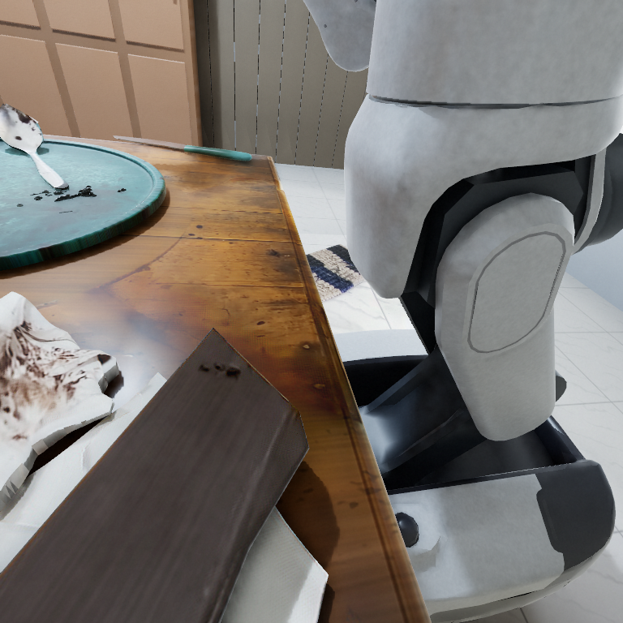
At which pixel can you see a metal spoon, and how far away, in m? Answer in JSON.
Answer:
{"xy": [23, 139], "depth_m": 0.384}

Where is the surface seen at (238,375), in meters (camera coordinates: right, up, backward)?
(-0.032, -0.028, -0.144)

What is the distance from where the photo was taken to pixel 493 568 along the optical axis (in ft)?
1.692

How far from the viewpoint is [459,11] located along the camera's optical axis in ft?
0.717

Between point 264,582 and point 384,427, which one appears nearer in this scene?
point 264,582

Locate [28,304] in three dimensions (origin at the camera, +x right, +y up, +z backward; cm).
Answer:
(-14.8, 0.4, -17.0)

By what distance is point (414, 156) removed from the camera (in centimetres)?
26.5

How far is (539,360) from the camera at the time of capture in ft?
1.426

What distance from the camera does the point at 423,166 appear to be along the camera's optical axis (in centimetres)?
26.4

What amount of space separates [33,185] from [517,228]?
0.454 meters

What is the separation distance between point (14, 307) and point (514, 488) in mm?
752

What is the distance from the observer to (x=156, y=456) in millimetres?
112

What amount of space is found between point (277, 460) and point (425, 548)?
52.0cm

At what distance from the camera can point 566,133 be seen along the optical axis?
0.793 feet

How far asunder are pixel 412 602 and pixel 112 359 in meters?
0.167

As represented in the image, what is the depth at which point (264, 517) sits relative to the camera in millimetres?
104

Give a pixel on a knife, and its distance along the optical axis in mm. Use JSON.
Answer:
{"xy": [231, 156], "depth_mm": 487}

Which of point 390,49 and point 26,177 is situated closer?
point 390,49

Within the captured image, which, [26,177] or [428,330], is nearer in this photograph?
[26,177]
